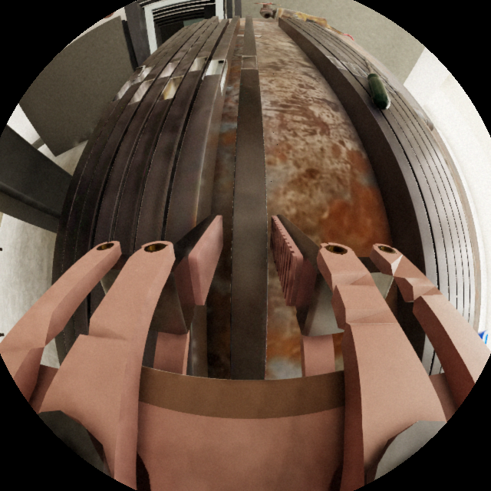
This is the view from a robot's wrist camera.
Question: Tell me which way, left or right, the TCP should go for the dark metal bar @ x=132, y=90.
Answer: Left.

Question: In the gripper's own coordinates, how far up or down is the long dark metal bar @ x=125, y=149 from its approach axis? [millimetres]
Answer: Up 62mm.

Question: In this image, is point x=297, y=192 less than 150mm from the tips of the fingers? Yes or no?
Answer: Yes.

Question: How far forward along the gripper's axis does the dark metal bar @ x=132, y=90 sit relative to the gripper's fingertips? [millimetres]
Answer: About 91mm.

Question: How far is the dark metal bar @ x=132, y=90 displaced vertically from the end effector's aim, in the end effector frame? [millimetres]
Answer: Up 155mm.

